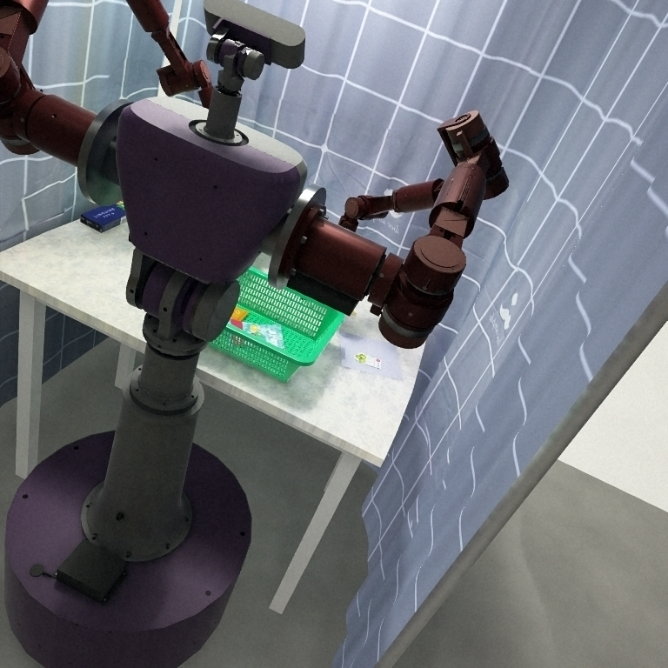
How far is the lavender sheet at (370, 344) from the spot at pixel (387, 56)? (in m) 0.71
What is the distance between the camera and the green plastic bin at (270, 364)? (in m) 1.30
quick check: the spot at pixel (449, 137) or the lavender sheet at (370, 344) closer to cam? spot at pixel (449, 137)
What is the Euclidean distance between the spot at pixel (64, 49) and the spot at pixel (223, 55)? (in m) 0.69
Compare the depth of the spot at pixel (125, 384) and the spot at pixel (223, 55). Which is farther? spot at pixel (125, 384)
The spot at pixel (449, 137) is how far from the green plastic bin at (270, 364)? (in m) 0.59
